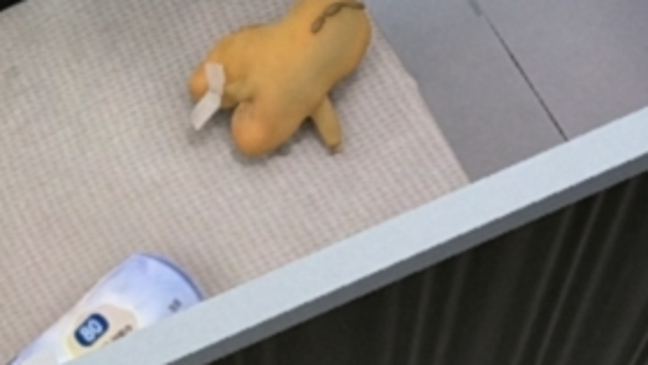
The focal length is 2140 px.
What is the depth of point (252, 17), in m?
2.38
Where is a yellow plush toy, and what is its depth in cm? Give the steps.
Pixel: (303, 66)
Endpoints: (255, 155), (295, 2)
Apparent span = √((295 - 255)² + (155 - 2)²) = 158 px
True span ≈ 17.2 cm
Distance = focal length · true span / apparent span = 2140 · 17.2 / 158 = 233.0 cm
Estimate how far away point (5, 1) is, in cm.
261.2
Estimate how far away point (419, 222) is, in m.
1.18
